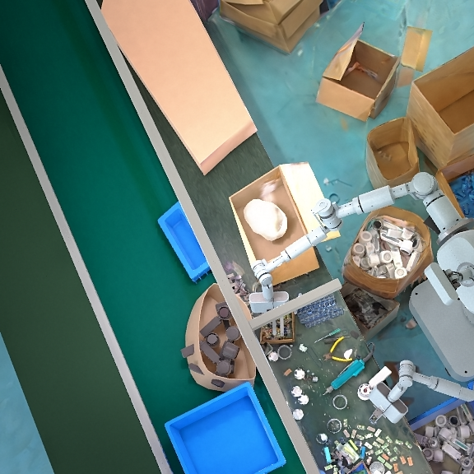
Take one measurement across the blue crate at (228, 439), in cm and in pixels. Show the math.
Real size ≈ 38.1 cm
Opposite edges: (180, 462), (268, 422)
Size in the image = √((268 - 180)² + (462 - 422)²) = 97 px
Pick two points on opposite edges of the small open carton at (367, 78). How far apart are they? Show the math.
Real size ≈ 39.5 cm
Opposite edges: (333, 57), (392, 94)
Size in the image = √((392 - 333)² + (94 - 57)²) = 70 px
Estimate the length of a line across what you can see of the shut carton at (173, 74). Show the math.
Real size ≈ 36.6 cm
Opposite edges: (148, 91), (214, 47)
Size in the image = √((214 - 148)² + (91 - 47)²) = 79 px
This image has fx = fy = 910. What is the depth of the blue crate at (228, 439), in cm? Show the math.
Depth = focal length · real size / size in the image = 910 · 38.1 / 97 = 357.4 cm
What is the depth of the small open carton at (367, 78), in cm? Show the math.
Depth = focal length · real size / size in the image = 910 · 39.5 / 70 = 513.5 cm
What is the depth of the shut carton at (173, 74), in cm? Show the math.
Depth = focal length · real size / size in the image = 910 · 36.6 / 79 = 421.6 cm
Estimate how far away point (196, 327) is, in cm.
381.6
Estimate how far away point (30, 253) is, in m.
4.053
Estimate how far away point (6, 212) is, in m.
4.117
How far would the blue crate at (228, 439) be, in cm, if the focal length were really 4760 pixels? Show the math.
Depth = focal length · real size / size in the image = 4760 · 38.1 / 97 = 1869.6 cm
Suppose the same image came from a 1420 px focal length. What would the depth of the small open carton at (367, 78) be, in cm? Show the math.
Depth = focal length · real size / size in the image = 1420 · 39.5 / 70 = 801.3 cm
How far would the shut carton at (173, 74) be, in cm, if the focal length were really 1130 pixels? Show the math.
Depth = focal length · real size / size in the image = 1130 · 36.6 / 79 = 523.5 cm
